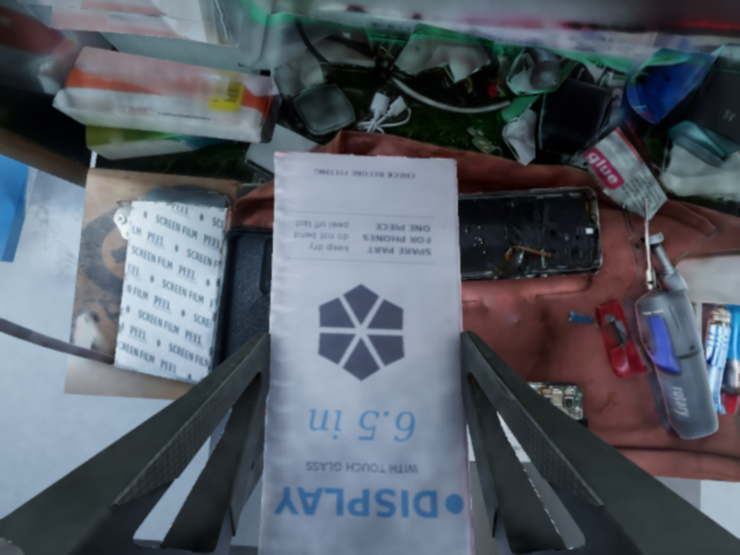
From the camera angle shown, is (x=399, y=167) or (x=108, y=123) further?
(x=108, y=123)

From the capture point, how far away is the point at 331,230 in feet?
0.34

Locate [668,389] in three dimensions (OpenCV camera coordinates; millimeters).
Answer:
(277, 103, 218)

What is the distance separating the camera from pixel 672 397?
0.22 metres

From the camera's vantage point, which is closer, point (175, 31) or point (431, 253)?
point (431, 253)

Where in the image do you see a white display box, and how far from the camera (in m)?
(377, 252), 0.102 m

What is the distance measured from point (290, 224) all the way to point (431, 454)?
11.2 centimetres

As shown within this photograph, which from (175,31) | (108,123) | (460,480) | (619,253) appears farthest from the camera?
(619,253)

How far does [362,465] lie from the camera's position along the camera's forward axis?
9.5 cm

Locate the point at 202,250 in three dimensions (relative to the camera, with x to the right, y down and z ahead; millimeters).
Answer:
(-151, -25, 213)

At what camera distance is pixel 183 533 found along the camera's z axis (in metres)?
0.07

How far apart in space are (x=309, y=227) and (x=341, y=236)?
0.01 meters

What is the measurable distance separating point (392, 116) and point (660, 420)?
40.2 centimetres

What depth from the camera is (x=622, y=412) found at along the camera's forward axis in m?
0.23

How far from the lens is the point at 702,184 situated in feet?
0.78

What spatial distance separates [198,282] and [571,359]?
36.3 centimetres

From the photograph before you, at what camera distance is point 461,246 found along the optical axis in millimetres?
232

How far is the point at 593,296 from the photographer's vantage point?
0.776ft
